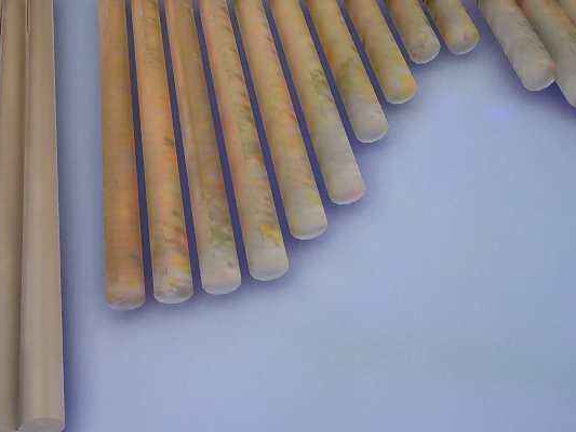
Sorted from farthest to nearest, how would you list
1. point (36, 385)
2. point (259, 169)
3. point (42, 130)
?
point (42, 130) > point (259, 169) > point (36, 385)

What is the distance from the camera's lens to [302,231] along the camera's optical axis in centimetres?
17.2

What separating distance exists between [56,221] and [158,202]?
0.099 feet

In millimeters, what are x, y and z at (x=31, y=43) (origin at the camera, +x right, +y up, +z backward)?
(-87, 59, -233)

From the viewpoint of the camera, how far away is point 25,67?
23.2 cm

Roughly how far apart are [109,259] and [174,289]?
19 mm

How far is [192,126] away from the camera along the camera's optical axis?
0.636 feet

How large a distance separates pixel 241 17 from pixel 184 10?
0.068 ft

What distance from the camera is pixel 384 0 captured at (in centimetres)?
22.5

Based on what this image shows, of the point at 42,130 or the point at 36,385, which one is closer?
the point at 36,385

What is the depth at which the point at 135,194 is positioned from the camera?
0.18 meters

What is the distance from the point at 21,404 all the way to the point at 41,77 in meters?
0.11

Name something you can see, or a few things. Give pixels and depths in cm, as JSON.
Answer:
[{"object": "tan stick", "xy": [114, 106], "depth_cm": 20.4}]

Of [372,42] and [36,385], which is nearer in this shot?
[36,385]

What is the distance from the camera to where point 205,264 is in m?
0.16

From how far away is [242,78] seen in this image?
0.683 ft

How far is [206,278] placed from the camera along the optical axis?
162mm

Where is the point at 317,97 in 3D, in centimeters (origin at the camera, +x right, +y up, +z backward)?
(0.8, 3.3, -19.4)
